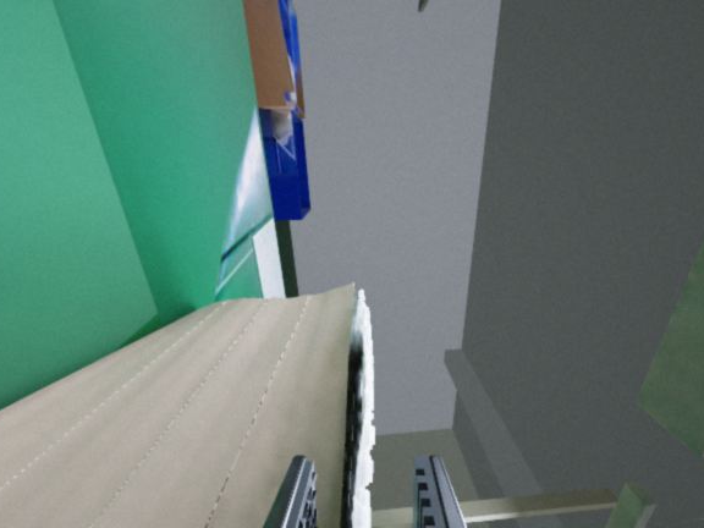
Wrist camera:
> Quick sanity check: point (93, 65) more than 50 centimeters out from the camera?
Nope.
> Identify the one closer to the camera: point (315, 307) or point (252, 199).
It's point (315, 307).
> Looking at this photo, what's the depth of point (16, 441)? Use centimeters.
Somewhere near 18.1 centimeters.
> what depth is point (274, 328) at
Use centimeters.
30.6 centimeters, roughly.
